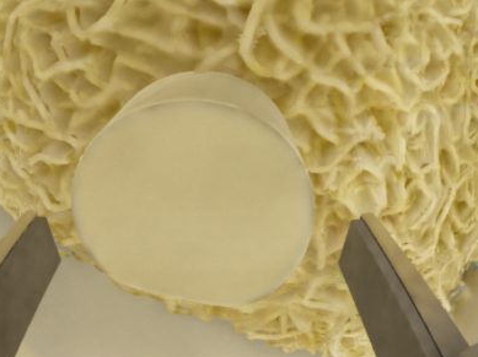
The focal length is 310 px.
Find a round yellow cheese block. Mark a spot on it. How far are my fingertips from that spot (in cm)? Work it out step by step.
Where the fingertips would meet: pixel (196, 248), depth ~ 8.1 cm
Round yellow cheese block: pixel (140, 200), depth ~ 8.4 cm
Forward = object depth - fingertip depth = 8.4 - 8.1 = 0.3 cm
Right of the fingertips ~ -1.5 cm
Down from the fingertips ~ -1.3 cm
Straight-line distance = sqrt(forward**2 + right**2 + down**2) = sqrt(0.3**2 + (-1.5)**2 + (-1.3)**2) = 2.0 cm
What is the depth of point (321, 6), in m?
0.108
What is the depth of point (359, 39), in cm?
10.9
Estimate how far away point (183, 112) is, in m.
0.078
